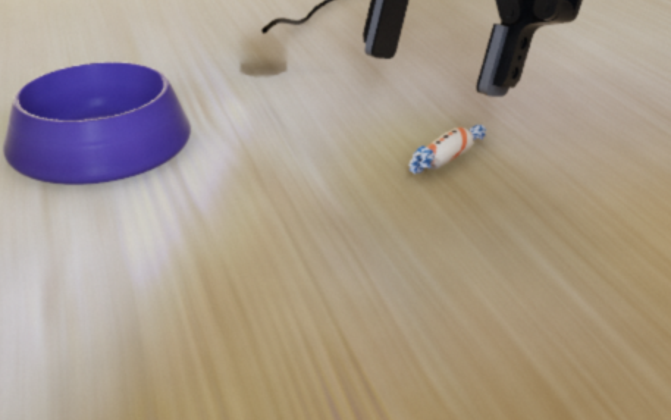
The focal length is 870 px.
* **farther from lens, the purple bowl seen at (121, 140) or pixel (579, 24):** pixel (579, 24)
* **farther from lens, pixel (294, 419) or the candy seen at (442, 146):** the candy seen at (442, 146)
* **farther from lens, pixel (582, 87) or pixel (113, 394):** pixel (582, 87)
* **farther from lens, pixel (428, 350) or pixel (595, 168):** pixel (595, 168)
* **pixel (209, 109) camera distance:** 599 mm
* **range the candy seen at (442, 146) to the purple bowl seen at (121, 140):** 188 mm
